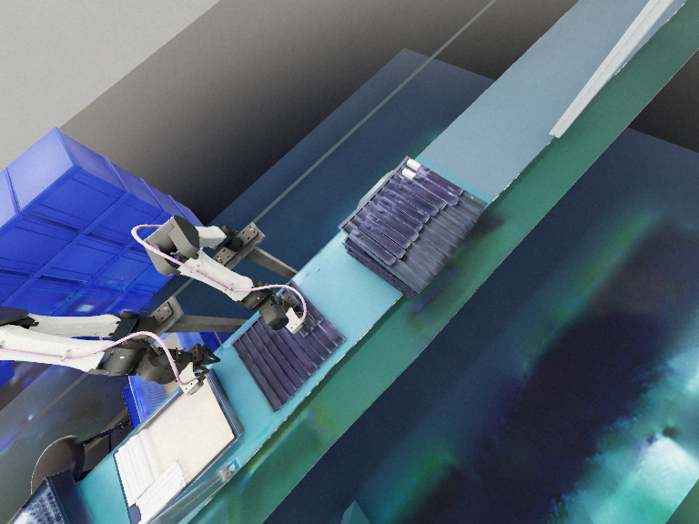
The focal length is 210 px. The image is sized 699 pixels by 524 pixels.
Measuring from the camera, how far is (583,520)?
1.110 meters

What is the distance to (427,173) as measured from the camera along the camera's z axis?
0.768m

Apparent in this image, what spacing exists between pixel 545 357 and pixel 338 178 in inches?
85.57

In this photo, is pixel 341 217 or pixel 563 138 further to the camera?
pixel 341 217

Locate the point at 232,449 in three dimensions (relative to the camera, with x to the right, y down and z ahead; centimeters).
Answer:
(-45.7, 73.5, 81.8)

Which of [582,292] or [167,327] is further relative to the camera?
[582,292]

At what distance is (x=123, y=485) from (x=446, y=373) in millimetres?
1658

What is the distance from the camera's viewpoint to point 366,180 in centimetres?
206.7

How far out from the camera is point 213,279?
0.521 meters

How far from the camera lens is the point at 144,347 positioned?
565 millimetres

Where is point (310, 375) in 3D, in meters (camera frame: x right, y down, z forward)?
(-0.153, 0.448, 0.828)

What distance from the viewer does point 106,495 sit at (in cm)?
86.0

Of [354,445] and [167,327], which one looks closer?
[167,327]

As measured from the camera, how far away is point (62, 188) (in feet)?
4.224

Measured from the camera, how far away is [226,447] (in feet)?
2.530

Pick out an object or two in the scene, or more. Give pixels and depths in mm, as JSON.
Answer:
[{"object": "dark slotted rack", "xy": [427, 256], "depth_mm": 704}, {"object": "purple-grey tube", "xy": [392, 246], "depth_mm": 698}]

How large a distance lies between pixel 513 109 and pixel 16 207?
2839mm

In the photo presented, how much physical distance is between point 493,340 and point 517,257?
646mm
